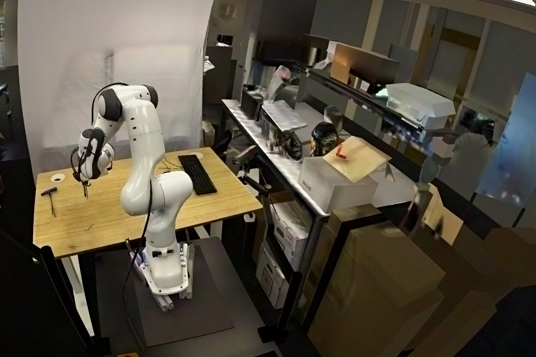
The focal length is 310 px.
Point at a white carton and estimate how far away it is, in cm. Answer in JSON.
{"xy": [335, 188], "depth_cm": 145.3}
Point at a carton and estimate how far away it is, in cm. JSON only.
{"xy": [377, 239], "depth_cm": 135.7}
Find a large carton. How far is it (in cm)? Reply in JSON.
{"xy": [342, 293], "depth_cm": 145.1}
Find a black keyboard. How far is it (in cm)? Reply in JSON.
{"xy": [197, 171], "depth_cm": 184.8}
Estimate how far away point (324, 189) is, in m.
1.518
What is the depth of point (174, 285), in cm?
101.2
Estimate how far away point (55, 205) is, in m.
1.311
